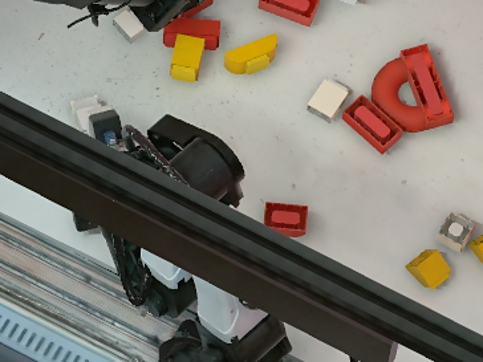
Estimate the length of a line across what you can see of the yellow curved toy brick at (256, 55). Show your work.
Physical span ~ 6.2 cm
Opposite edges: (225, 68), (275, 48)
Span in the image = sqrt((275 - 225)**2 + (68 - 48)**2) = 54 px
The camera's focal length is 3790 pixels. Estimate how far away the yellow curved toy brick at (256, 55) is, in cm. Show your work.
Distance from the camera = focal length * physical span / span in the image = 3790 * 6.2 / 54 = 435.1 cm
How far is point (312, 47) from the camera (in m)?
4.317
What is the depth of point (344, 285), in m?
3.153
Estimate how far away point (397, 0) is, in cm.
434.9
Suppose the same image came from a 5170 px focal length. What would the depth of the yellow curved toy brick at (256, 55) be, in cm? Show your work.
Distance from the camera = focal length * physical span / span in the image = 5170 * 6.2 / 54 = 593.6 cm
